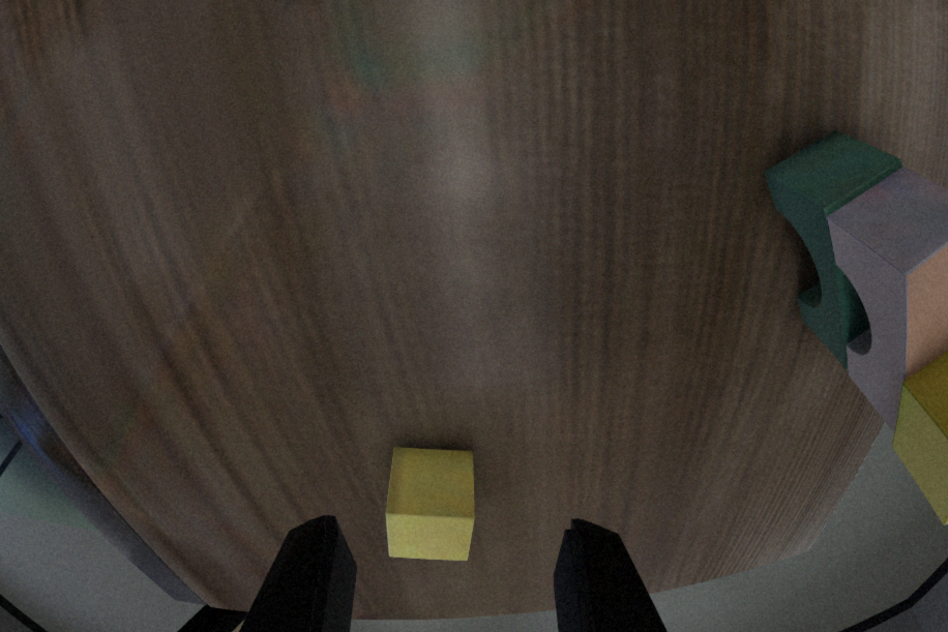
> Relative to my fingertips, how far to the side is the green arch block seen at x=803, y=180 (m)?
0.092 to the right
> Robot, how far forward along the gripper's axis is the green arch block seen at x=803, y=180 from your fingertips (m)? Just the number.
0.043
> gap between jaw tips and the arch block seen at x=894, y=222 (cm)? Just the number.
12.8
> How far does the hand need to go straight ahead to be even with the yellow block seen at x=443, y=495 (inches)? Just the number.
1.5
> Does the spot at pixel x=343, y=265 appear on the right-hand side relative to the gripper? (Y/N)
N
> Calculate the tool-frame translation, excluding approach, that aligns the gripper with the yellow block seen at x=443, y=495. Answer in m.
0.004 to the left / 0.028 down
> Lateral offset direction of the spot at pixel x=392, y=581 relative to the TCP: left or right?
left
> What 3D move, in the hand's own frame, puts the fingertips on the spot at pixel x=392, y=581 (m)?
0.033 to the left / 0.138 down / 0.062 forward
